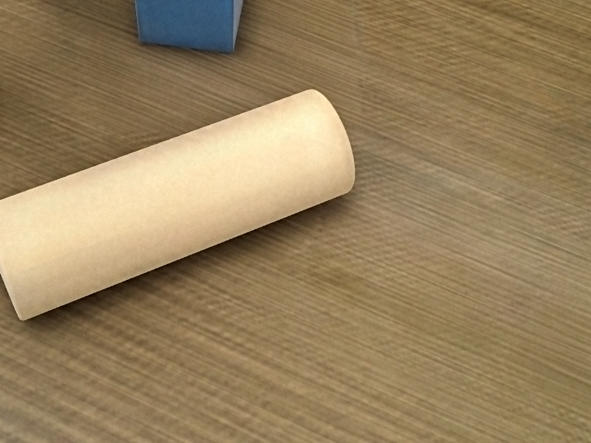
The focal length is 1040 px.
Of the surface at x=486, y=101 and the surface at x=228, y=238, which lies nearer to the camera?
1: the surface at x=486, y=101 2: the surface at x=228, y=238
2
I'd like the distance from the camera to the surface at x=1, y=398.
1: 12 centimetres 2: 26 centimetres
2
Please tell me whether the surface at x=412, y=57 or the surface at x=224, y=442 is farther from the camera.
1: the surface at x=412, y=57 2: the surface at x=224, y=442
1
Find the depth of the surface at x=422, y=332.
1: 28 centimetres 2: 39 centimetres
1
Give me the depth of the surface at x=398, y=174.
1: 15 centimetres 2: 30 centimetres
2
